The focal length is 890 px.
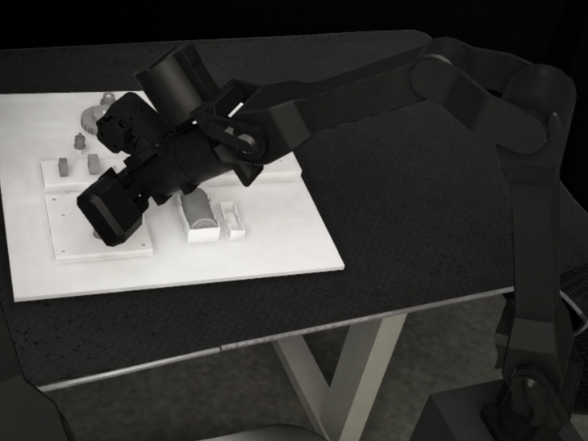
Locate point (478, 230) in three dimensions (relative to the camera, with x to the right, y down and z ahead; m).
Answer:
(0.246, 0.014, 1.192)

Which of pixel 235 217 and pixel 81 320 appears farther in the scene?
pixel 235 217

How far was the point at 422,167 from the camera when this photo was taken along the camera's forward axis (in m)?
1.28

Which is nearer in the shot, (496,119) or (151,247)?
(496,119)

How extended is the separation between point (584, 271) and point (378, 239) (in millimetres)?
280

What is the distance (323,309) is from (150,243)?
0.21m

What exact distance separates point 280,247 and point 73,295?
254mm

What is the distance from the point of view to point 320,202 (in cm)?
117.7

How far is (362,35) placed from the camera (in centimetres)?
153.7

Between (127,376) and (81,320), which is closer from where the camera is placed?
(81,320)

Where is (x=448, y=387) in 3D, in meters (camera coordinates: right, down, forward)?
(0.350, 0.379, 2.029)

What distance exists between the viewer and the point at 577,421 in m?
2.02

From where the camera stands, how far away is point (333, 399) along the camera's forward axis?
5.848 ft

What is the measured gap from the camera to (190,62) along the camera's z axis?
0.83 meters

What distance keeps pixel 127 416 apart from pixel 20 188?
854 millimetres

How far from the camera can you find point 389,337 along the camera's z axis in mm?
1601

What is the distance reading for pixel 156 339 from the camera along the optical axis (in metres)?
0.95

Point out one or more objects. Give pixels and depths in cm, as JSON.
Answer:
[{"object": "thick cylinder", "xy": [200, 205], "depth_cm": 106.7}]
